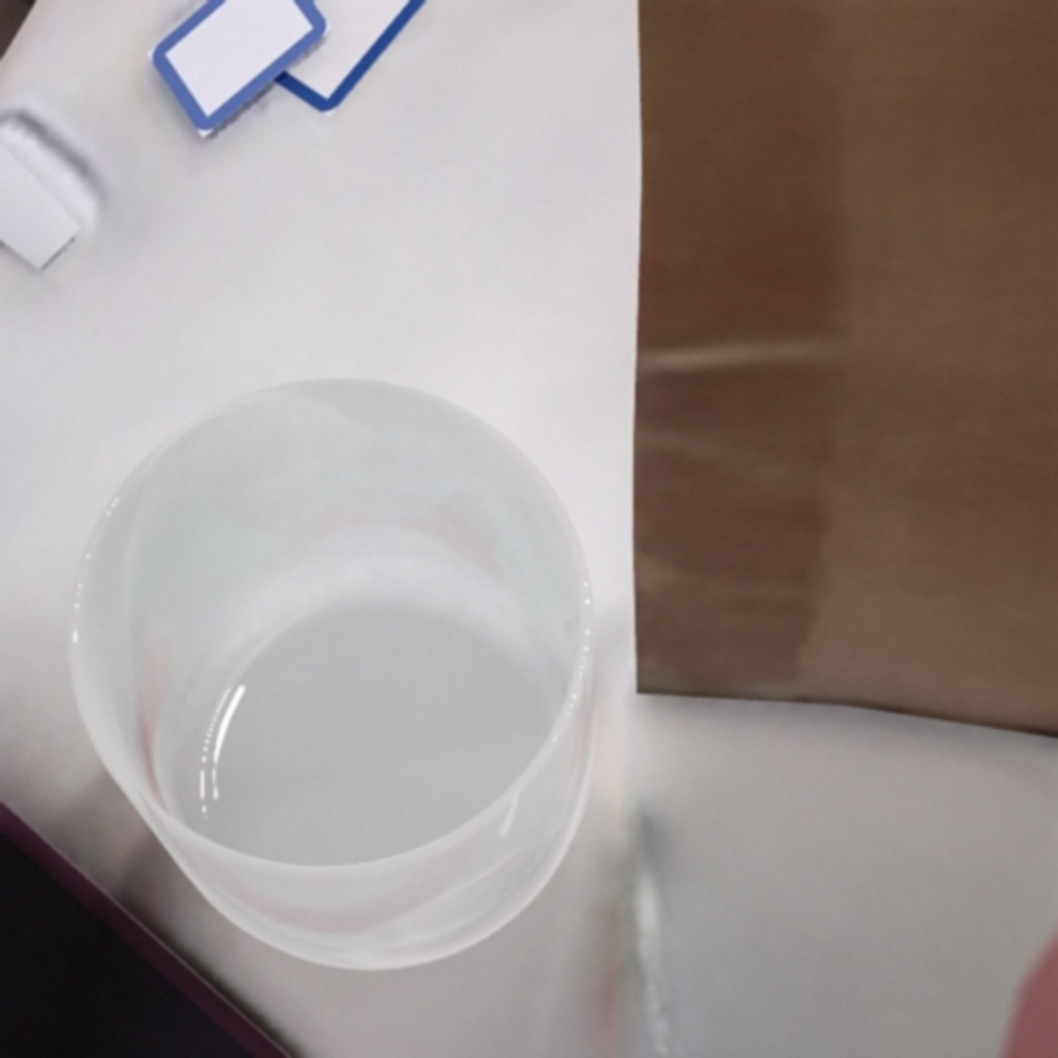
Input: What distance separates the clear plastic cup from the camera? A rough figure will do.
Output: around 0.50 meters
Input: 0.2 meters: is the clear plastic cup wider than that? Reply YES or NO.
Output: NO
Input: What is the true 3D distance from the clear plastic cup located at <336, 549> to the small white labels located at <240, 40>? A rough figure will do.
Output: around 0.10 meters
